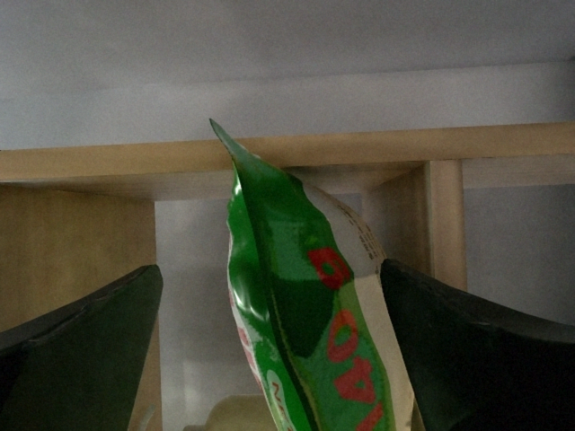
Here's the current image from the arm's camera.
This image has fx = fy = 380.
I need the actual distance from the surface at 367,338 to the surface at 500,128, not the on-screen one.
[A] 15 centimeters [B] 11 centimeters
Answer: [B]
How far is the surface at 459,276 located from the surface at 544,392?
[A] 72 centimeters [B] 19 centimeters [C] 10 centimeters [D] 37 centimeters
Answer: [C]
If you measured from the camera, how much farther would the surface at 500,128 be than the surface at 544,392?
[A] 5 centimeters [B] 9 centimeters
Answer: [B]
How far into the scene is the surface at 284,226, counting from the camera?
[A] 27 centimeters [B] 14 centimeters
Answer: [B]
What's the camera's distance to the surface at 93,214?
[A] 45 centimeters [B] 26 centimeters [C] 9 centimeters [D] 15 centimeters
Answer: [B]
How far away from the viewer does the surface at 367,338 sit?
[A] 23 centimeters [B] 11 centimeters [C] 34 centimeters [D] 16 centimeters
Answer: [D]
What's the depth of the surface at 260,256 in this frame?
[A] 107 centimeters [B] 12 centimeters [C] 52 centimeters [D] 25 centimeters
Answer: [B]
Depth estimate for the surface at 459,276, please.
[A] 23 centimeters [B] 11 centimeters [C] 8 centimeters [D] 16 centimeters
Answer: [D]
